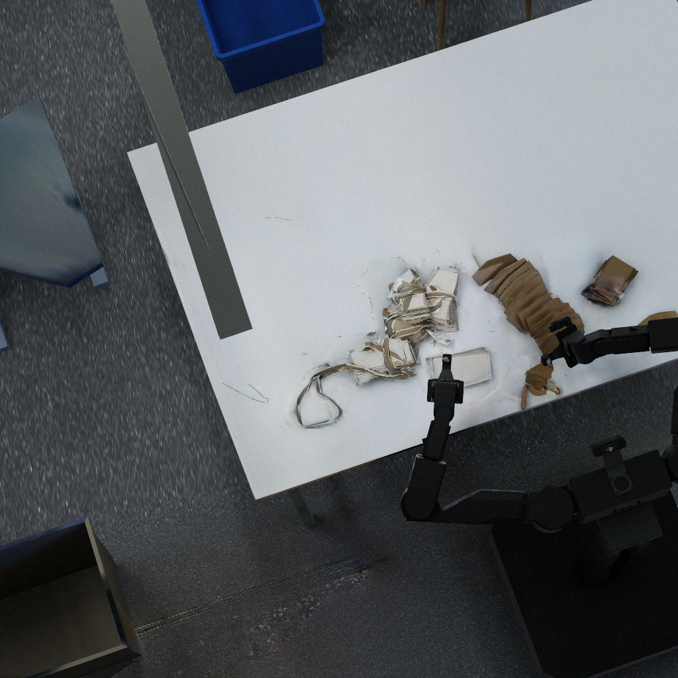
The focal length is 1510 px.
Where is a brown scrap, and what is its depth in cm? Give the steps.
Pixel: (537, 386)
Edge pixels: (527, 388), (552, 378)
Span in pixels = √((552 - 527)² + (388 - 378)²) = 27 px
Physical span ≈ 8.0 cm
Distance = focal length · physical span / span in pixels = 1510 · 8.0 / 27 = 447.4 cm
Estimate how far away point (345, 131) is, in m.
4.78
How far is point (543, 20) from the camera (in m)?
4.85
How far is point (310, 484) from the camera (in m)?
5.34
